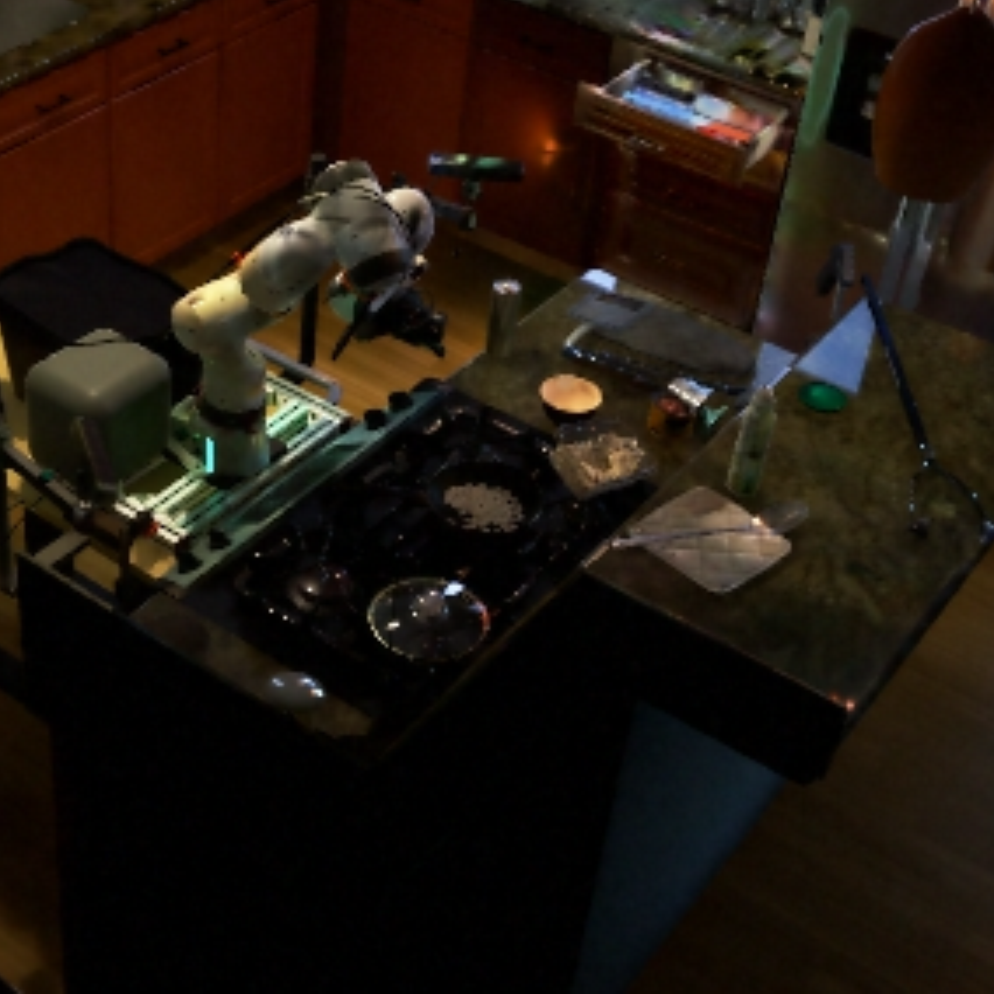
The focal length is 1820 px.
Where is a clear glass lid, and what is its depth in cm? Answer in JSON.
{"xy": [421, 607], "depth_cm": 286.1}
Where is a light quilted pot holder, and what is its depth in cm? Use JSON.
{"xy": [722, 554], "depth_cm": 288.1}
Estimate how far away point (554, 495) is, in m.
3.26
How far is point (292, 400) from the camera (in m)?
3.56
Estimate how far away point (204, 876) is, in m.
2.74
